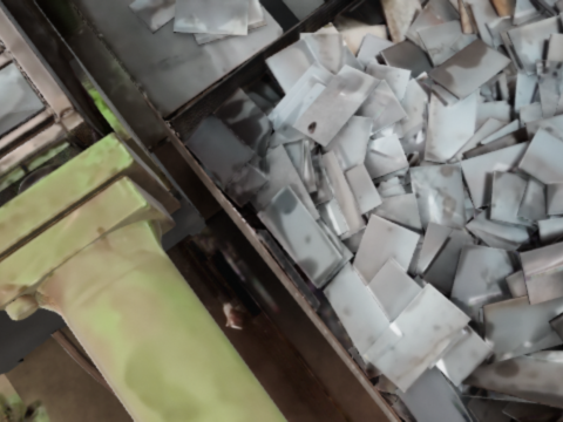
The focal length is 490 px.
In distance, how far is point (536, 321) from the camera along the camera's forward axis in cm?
52.3

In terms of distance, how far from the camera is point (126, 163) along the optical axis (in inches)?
18.47

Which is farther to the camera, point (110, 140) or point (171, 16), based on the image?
point (171, 16)

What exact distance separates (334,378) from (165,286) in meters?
0.991

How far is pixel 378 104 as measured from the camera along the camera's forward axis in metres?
0.660

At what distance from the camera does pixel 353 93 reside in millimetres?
647

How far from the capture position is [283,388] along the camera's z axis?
135.2 cm

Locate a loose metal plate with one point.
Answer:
[470,62]

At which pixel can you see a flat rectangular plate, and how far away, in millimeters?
(350, 311), 579 millimeters

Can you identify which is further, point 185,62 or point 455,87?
point 185,62

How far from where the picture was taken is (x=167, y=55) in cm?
77.6

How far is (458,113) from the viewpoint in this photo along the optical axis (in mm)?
657

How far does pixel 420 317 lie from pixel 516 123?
0.293 m

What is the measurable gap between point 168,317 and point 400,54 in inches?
19.19

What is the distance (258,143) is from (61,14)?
14.14 inches

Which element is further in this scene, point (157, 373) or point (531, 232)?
point (531, 232)

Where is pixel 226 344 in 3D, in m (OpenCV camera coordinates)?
(-0.054, 0.134, 0.498)

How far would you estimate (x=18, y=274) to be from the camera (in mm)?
450

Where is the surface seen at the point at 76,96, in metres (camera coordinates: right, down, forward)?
(-0.246, -0.138, 0.607)
